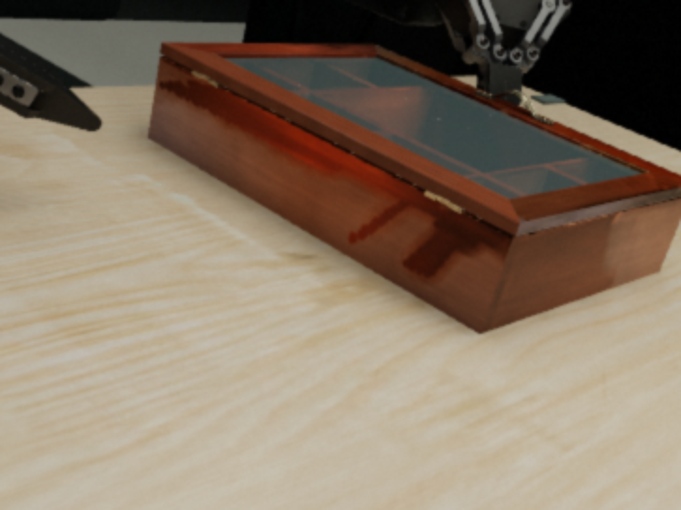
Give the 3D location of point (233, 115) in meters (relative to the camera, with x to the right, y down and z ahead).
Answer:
(-0.059, -0.077, 0.578)

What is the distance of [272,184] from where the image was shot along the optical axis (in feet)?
1.85

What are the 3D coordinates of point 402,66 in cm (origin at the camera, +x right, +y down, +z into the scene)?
(4.2, -12.7, 71.0)

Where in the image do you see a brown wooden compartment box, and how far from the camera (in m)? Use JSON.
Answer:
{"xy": [246, 113], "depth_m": 0.571}

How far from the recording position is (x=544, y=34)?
713 millimetres

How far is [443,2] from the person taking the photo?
722 millimetres

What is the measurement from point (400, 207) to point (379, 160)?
0.03 meters

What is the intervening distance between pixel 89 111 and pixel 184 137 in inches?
5.06

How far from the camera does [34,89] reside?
0.46 meters

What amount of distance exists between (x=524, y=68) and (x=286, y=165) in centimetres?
24.0

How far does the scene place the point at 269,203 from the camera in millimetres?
570

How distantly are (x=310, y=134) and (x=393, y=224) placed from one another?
6.9cm

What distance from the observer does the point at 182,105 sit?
60.6 cm

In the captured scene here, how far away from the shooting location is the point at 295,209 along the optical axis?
0.56 m

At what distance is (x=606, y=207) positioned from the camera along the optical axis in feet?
1.72
